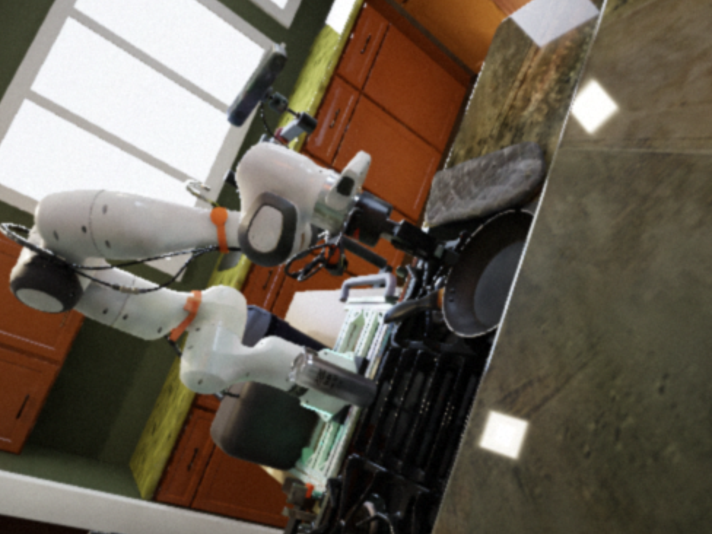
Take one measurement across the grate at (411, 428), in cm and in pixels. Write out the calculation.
True size ≈ 21.1 cm
Opposite edges: (397, 471), (436, 353)
Apparent size = √((436 − 397)² + (471 − 353)²) = 124 px
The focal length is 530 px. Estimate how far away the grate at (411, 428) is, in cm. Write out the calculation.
Depth = focal length × true size ÷ apparent size = 530 × 21.1 ÷ 124 = 90.2 cm
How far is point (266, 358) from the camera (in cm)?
116.3
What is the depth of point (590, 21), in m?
0.984
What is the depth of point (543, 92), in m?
1.017
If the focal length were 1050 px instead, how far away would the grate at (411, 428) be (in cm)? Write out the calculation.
Depth = focal length × true size ÷ apparent size = 1050 × 21.1 ÷ 124 = 178.7 cm
